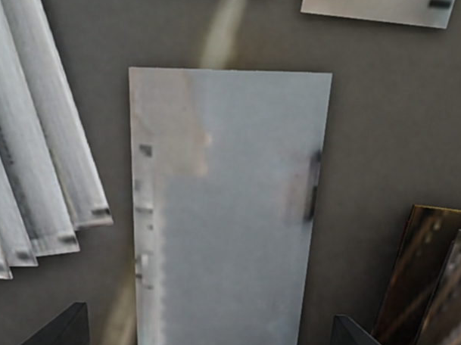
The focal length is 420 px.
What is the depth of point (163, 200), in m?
0.112
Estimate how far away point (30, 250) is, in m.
0.110
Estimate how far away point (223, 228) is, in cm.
11.3
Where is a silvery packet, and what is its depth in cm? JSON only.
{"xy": [198, 337], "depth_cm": 12.6}
